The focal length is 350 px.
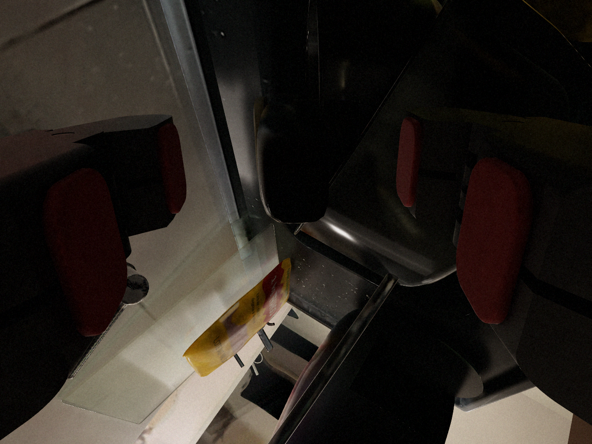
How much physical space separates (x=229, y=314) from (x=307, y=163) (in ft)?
1.647

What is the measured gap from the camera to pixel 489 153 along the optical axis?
81mm

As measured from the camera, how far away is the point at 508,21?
0.741 ft

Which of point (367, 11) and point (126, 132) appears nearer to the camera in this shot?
point (126, 132)

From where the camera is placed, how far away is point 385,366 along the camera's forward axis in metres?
0.699

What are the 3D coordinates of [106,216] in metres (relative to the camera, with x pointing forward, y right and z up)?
(0.084, -0.045, 0.001)

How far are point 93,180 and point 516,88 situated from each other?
0.237 m

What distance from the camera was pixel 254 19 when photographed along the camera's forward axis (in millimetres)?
316

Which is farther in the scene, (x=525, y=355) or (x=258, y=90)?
(x=258, y=90)

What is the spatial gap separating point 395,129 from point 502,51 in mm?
94

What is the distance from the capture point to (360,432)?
1.394 feet

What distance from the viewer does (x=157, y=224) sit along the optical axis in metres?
0.134

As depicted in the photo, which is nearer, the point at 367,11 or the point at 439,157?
the point at 439,157

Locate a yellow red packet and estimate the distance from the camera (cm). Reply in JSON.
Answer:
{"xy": [268, 296], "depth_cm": 61.5}

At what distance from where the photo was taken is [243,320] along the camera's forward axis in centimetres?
59.4

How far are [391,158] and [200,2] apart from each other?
10.29 inches

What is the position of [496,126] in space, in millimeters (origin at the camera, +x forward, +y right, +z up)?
(96, 55, 26)

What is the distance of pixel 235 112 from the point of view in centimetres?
43.0
